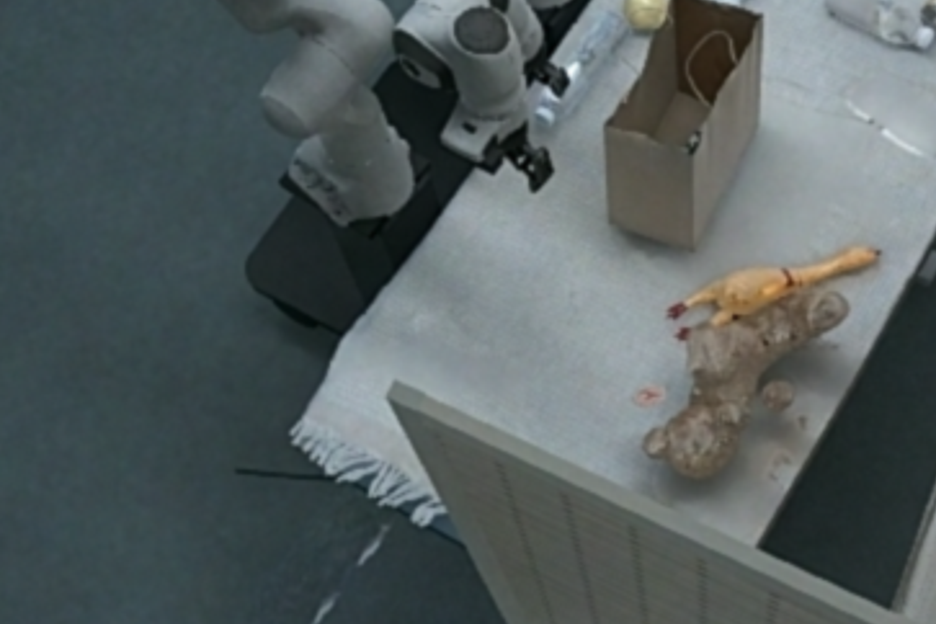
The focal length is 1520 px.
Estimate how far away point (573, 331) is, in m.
2.414
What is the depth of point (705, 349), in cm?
219.4
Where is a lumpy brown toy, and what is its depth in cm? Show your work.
Position in the image: (712, 408)
Endpoints: (659, 458), (795, 288)
Apparent size = sqrt((795 - 659)^2 + (458 - 288)^2) = 218 px
True size: about 32.9 cm
Distance from the camera = focal length * true size / apparent size = 1520 * 32.9 / 218 = 229.4 cm
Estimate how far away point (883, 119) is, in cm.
248.9
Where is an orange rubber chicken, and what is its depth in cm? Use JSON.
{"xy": [736, 297], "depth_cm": 233.1}
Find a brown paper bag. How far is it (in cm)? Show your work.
Position in the image: (640, 150)
Endpoints: (641, 234), (718, 2)
Apparent size = sqrt((718 - 641)^2 + (234 - 2)^2) = 244 px
True size: about 37.9 cm
Distance from the camera = focal length * true size / apparent size = 1520 * 37.9 / 244 = 236.1 cm
